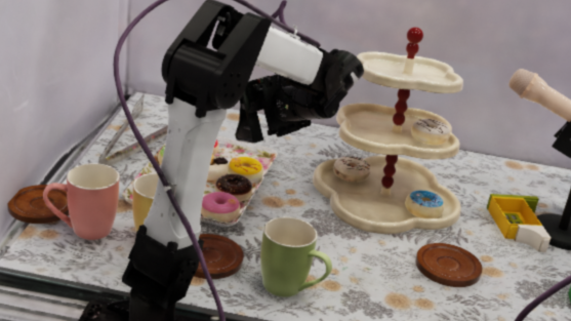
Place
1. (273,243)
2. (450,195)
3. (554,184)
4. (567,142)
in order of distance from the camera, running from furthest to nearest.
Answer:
(554,184), (450,195), (567,142), (273,243)

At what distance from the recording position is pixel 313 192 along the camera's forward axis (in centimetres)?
154.5

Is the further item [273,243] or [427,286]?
[427,286]

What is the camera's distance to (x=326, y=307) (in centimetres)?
124.1

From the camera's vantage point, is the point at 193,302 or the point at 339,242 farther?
the point at 339,242

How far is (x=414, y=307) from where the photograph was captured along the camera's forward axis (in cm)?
126.9

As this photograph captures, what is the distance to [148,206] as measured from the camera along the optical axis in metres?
1.268

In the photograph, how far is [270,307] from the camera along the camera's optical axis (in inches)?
48.18

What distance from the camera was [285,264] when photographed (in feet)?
3.953

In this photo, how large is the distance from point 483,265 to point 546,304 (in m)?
0.126

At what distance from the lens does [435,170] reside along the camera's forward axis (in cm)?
168.7

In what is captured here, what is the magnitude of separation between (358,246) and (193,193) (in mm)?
438

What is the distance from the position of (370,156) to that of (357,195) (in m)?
0.183

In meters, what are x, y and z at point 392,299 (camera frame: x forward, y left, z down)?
(1.278, -0.167, 0.218)

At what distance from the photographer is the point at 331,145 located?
1731 millimetres

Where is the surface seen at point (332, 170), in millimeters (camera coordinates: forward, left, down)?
(1620, -94, 20)

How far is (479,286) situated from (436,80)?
0.372m
